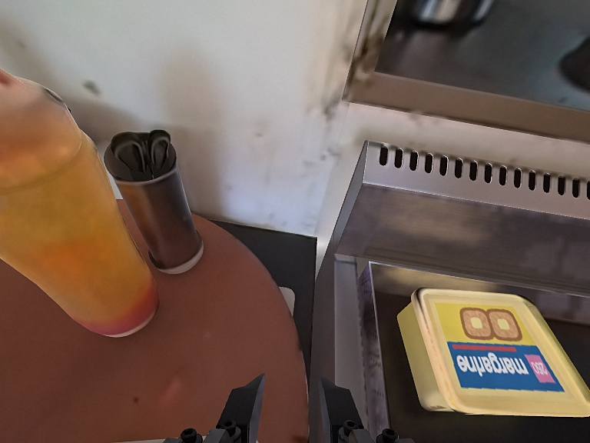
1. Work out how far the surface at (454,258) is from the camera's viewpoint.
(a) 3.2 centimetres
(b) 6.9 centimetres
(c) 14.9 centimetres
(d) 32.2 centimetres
d
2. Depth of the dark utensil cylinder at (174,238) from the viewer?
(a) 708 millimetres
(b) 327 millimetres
b
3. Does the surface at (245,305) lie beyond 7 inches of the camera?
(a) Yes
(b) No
a
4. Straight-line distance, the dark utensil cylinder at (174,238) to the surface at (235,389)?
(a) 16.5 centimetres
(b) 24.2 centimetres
b
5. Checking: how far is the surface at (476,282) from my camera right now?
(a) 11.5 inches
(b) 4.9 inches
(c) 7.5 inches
a
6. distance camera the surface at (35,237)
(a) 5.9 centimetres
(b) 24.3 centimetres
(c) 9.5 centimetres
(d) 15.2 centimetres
d
